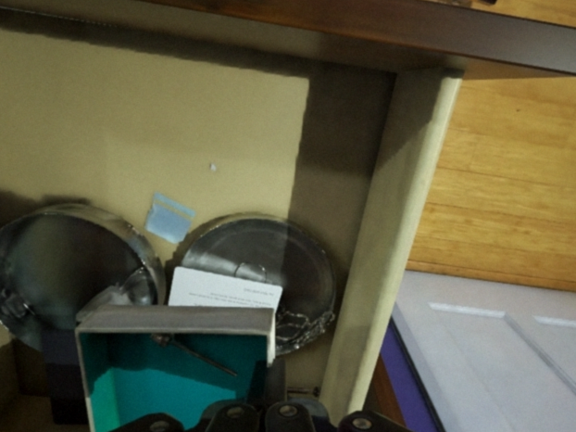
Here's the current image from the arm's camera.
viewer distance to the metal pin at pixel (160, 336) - 13.3 cm
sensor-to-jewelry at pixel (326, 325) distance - 28.3 cm
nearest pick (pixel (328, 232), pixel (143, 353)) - pixel (143, 353)
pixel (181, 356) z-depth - 14.2 cm
